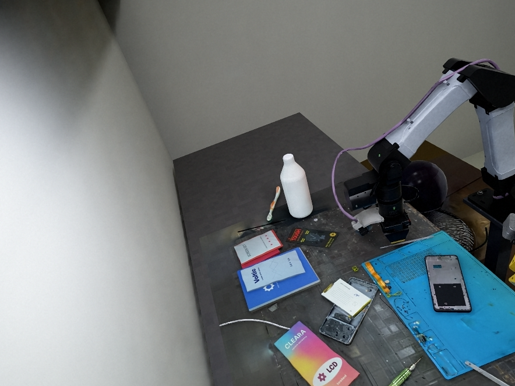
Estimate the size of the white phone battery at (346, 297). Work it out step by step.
True span ≈ 10.2 cm
Edge pixels: (329, 285), (363, 309)
Span in pixels = √((363 - 329)² + (309 - 285)²) = 42 px
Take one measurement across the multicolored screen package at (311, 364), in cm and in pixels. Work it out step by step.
True span ≈ 8.5 cm
Edge pixels: (301, 375), (329, 347)
Span in pixels = √((329 - 301)² + (375 - 347)²) = 40 px
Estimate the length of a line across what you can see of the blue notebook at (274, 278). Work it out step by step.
True span ≈ 19.4 cm
Edge pixels: (243, 292), (309, 263)
Span in pixels = √((309 - 243)² + (292 - 263)²) = 72 px
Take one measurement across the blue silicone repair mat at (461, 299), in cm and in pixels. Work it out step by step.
True span ≈ 33.2 cm
Edge pixels: (418, 240), (503, 356)
Span in pixels = √((503 - 418)² + (356 - 240)²) = 144 px
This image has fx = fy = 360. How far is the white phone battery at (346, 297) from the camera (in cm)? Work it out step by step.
Depth = focal length × true span / span in pixels = 360 × 10.2 / 42 = 87.4 cm
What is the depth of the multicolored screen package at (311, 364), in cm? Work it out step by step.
Depth = focal length × true span / span in pixels = 360 × 8.5 / 40 = 76.5 cm
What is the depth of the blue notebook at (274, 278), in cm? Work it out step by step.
Depth = focal length × true span / span in pixels = 360 × 19.4 / 72 = 97.0 cm
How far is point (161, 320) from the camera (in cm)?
67.3
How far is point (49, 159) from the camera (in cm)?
47.4
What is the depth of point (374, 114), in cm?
217.9
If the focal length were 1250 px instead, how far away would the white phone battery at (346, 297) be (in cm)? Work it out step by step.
Depth = focal length × true span / span in pixels = 1250 × 10.2 / 42 = 303.6 cm
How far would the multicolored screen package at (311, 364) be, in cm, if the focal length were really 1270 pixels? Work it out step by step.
Depth = focal length × true span / span in pixels = 1270 × 8.5 / 40 = 269.9 cm
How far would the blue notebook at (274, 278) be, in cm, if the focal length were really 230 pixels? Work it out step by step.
Depth = focal length × true span / span in pixels = 230 × 19.4 / 72 = 62.0 cm
